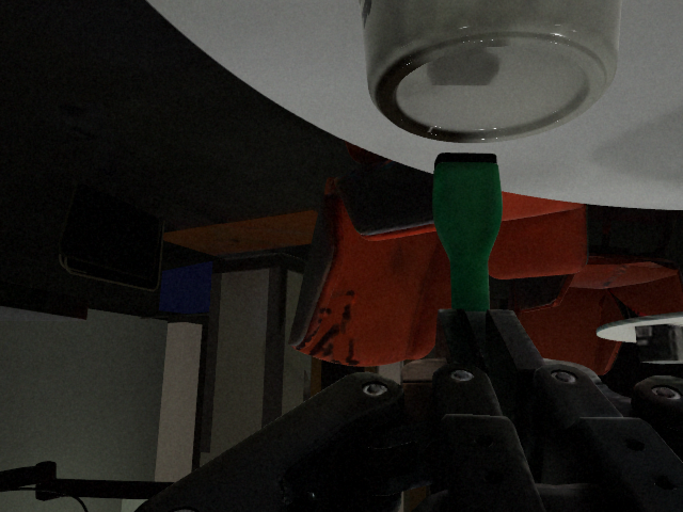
In camera coordinates, the spot at 490,460 has a depth of 9.0 cm.
Seen from the camera, the spot at 559,443 lies at a depth of 10.9 cm.
The range from the camera to the spot at 513,75 is 17.9 cm.
In this image, the depth of the spot at 654,468 is roughly 8.8 cm.
Measured from the camera, the farther of the spot at 602,107 and the spot at 510,229 is the spot at 510,229.
The real-world distance between the spot at 654,468 and the spot at 513,75 is approximately 12.5 cm.
The spot at 439,85 is at a depth of 18.7 cm.
